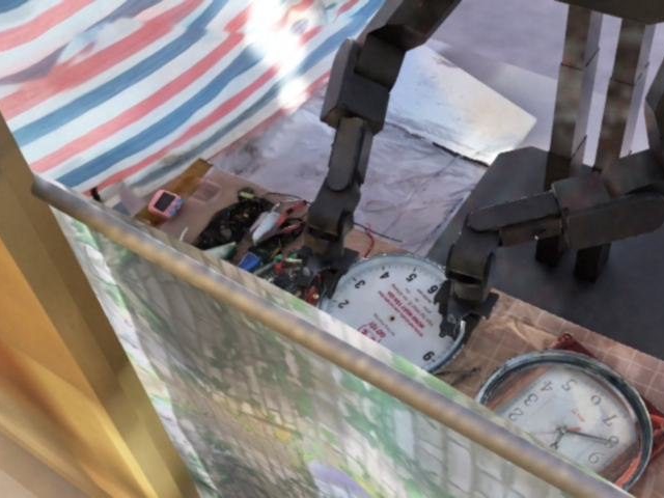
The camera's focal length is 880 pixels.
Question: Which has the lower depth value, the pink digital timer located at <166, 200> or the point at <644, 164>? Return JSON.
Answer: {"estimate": "point at <644, 164>"}

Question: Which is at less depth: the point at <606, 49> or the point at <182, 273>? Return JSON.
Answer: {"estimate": "point at <182, 273>"}

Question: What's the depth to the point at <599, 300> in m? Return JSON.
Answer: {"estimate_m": 1.96}

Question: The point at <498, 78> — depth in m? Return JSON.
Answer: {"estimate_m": 2.83}

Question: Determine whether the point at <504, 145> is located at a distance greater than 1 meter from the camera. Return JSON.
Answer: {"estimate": true}

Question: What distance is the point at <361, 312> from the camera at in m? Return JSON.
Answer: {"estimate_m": 1.67}

